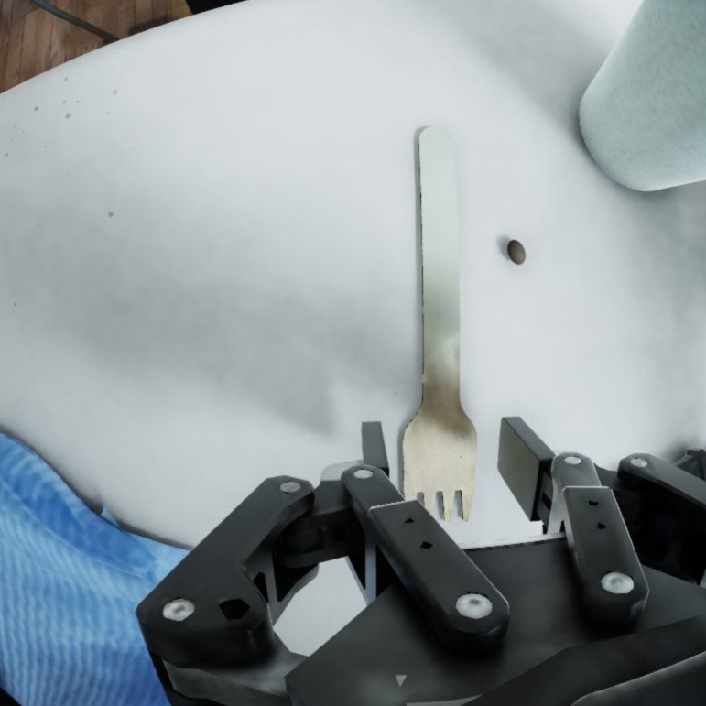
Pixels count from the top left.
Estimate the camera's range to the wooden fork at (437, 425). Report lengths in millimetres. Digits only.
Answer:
183
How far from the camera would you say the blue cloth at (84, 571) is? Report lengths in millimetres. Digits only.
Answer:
175
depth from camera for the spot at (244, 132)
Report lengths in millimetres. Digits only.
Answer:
179
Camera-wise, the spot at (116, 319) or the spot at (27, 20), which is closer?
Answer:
spot at (116, 319)
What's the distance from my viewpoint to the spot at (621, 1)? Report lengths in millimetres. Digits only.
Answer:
176
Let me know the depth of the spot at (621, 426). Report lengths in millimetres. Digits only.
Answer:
186
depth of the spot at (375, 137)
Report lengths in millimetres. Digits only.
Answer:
180
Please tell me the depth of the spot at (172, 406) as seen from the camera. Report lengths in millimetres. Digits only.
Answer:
184
